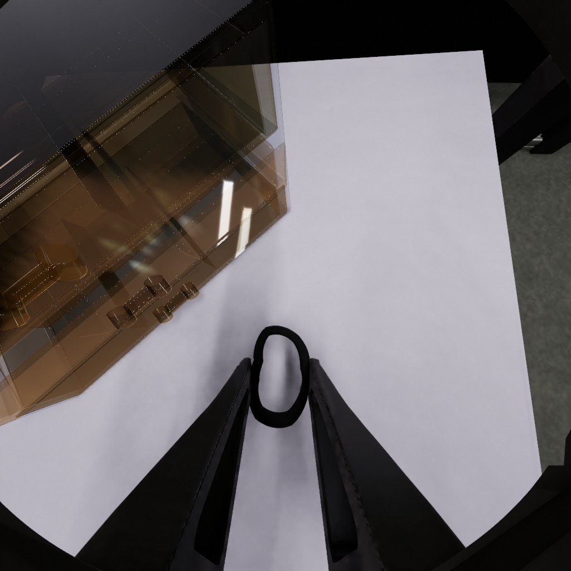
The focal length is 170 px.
Need the camera-distance difference: point x=276, y=299 minus the black ring at x=256, y=404.
=> About 4.8 centimeters further away.
Please tell me the depth of point x=294, y=257 as seen from the camera.
=> It's about 14.2 centimeters away.
Let me know the depth of point x=367, y=463.
=> Looks like 4.4 centimeters.
Report the depth value at point x=213, y=349.
=> 13.4 centimeters, roughly.
Where along the depth axis is point x=72, y=545, counting from the camera?
=> About 11.9 centimeters from the camera.
Tell me if point x=515, y=118 is nearer to the camera than 10 centimeters. True or false?
=> false
Based on this photo, what's the distance between point x=213, y=349 and the black ring at x=256, y=404?
=> My estimate is 6.3 centimeters.
